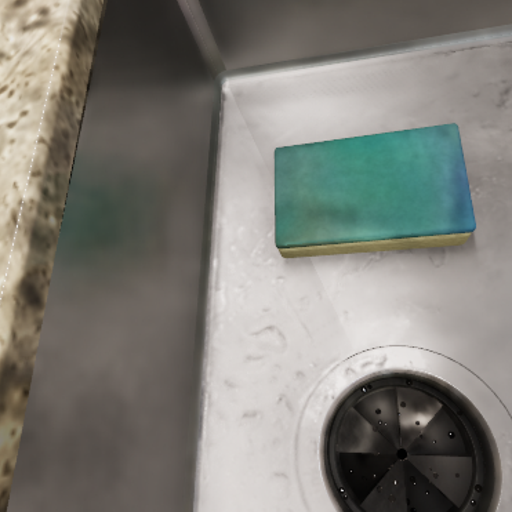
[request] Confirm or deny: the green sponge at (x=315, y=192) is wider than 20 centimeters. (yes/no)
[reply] No
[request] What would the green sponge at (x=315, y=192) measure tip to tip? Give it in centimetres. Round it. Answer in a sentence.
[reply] At its longest, the green sponge at (x=315, y=192) measures roughly 11 centimeters.
